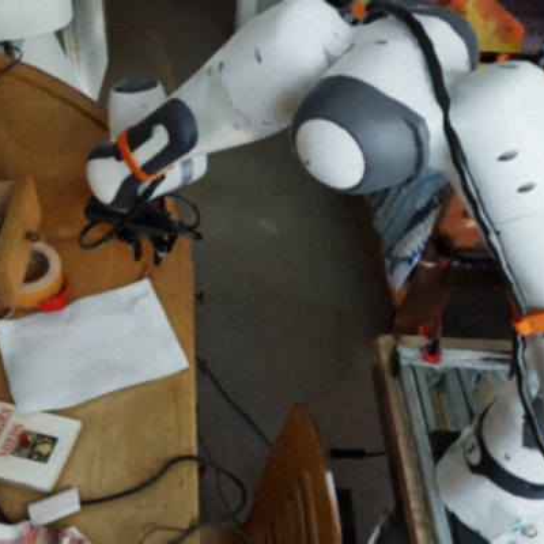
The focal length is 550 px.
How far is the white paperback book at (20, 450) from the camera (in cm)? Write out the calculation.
True size ~ 10.5 cm
Opposite edges: (12, 483), (30, 412)
Size in the image = sqrt((30 - 12)**2 + (483 - 412)**2) = 73 px
Depth = focal length * true size / size in the image = 550 * 10.5 / 73 = 79.1 cm
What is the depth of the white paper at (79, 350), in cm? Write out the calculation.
True size ~ 27.3 cm
Opposite edges: (5, 370), (169, 326)
Size in the image = sqrt((169 - 5)**2 + (370 - 326)**2) = 170 px
Depth = focal length * true size / size in the image = 550 * 27.3 / 170 = 88.3 cm
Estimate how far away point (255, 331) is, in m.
1.93
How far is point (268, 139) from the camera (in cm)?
284.1
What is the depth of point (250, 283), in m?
2.10
